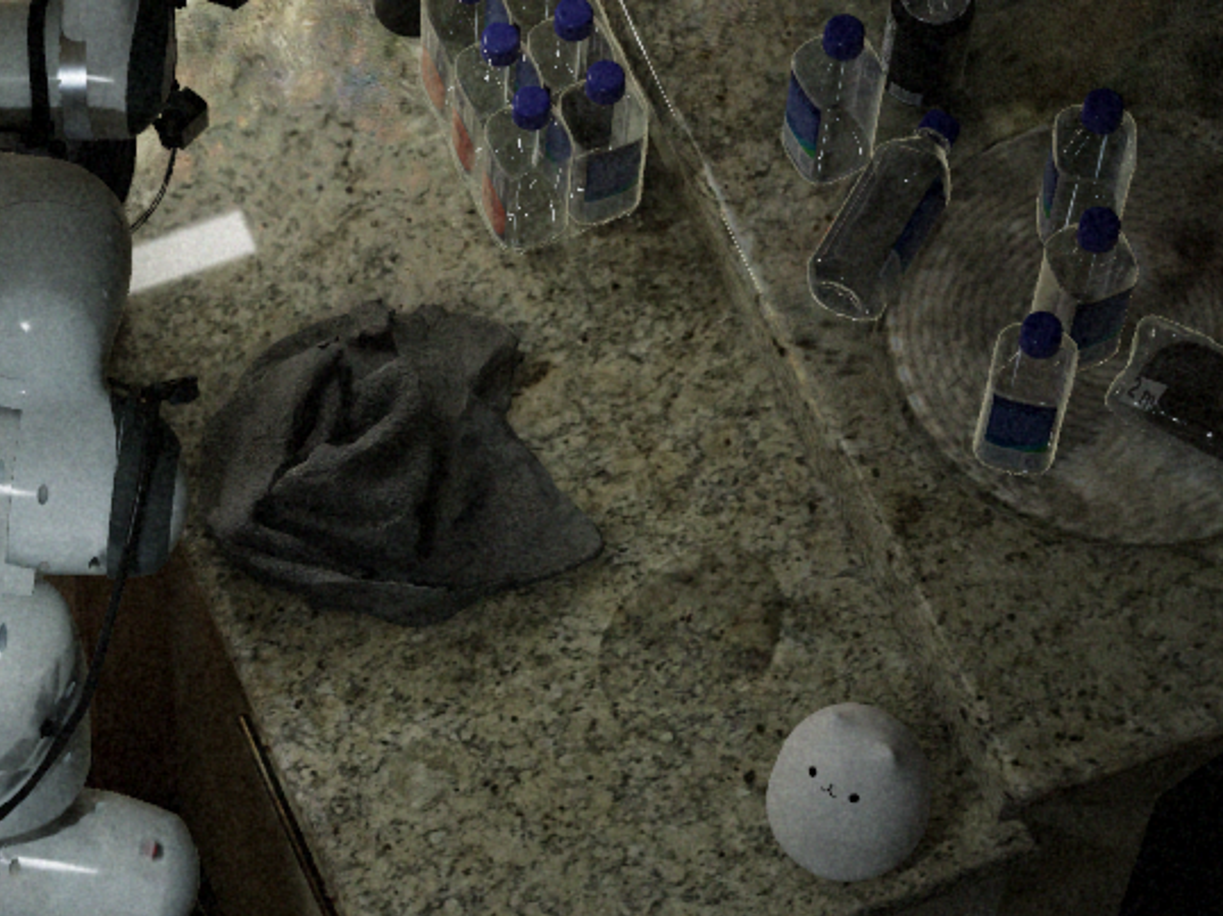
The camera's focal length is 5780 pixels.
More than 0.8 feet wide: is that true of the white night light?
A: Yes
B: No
B
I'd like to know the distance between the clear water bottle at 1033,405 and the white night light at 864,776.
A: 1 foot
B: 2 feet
A
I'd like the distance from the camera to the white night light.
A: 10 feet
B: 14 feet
B
